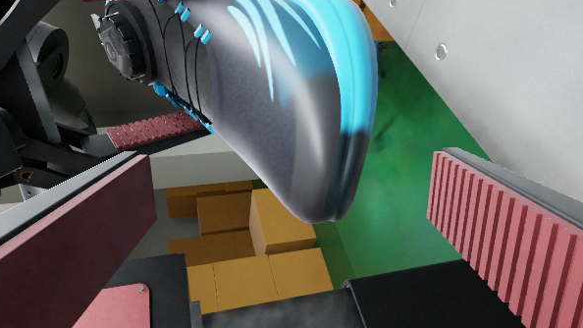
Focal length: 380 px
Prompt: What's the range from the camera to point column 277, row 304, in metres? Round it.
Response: 0.52 m

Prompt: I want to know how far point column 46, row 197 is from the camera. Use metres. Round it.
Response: 0.07 m

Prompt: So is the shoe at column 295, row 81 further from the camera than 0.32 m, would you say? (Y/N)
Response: N

